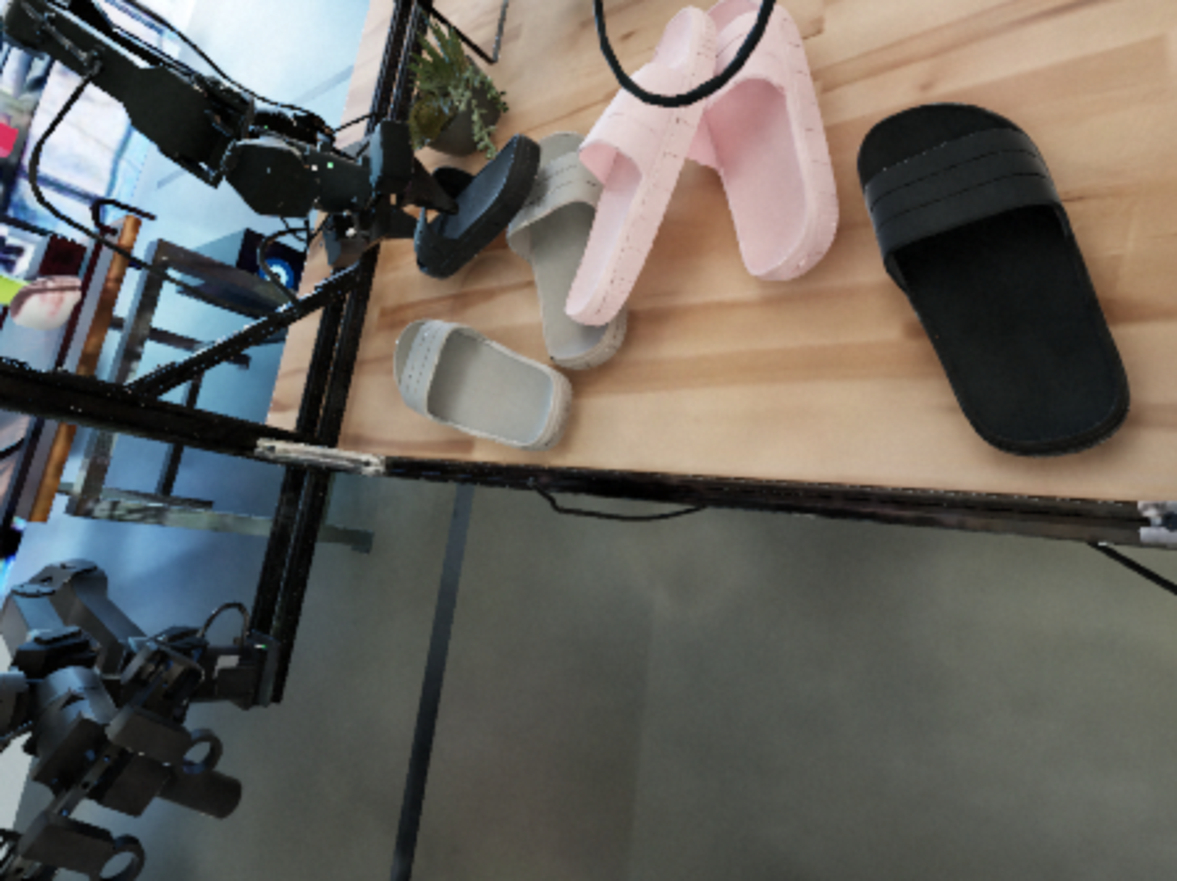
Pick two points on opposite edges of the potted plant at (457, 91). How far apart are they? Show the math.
True size ≈ 13.0 cm
Edge pixels: (457, 37), (457, 157)
Apparent size = 157 - 37 = 120 px
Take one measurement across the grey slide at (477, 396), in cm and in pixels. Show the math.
True size ≈ 8.9 cm
Edge pixels: (465, 432), (495, 344)
Apparent size = √((495 - 465)² + (432 - 344)²) = 93 px
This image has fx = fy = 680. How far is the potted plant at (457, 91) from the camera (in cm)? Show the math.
Depth = focal length × true size / apparent size = 680 × 13.0 / 120 = 73.7 cm
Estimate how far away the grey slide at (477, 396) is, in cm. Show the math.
Depth = focal length × true size / apparent size = 680 × 8.9 / 93 = 65.1 cm
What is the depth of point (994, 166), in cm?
38.4
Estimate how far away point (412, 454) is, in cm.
73.2
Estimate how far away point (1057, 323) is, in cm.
37.1
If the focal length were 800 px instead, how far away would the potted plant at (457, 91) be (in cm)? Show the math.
Depth = focal length × true size / apparent size = 800 × 13.0 / 120 = 86.7 cm
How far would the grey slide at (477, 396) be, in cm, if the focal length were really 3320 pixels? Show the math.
Depth = focal length × true size / apparent size = 3320 × 8.9 / 93 = 317.7 cm
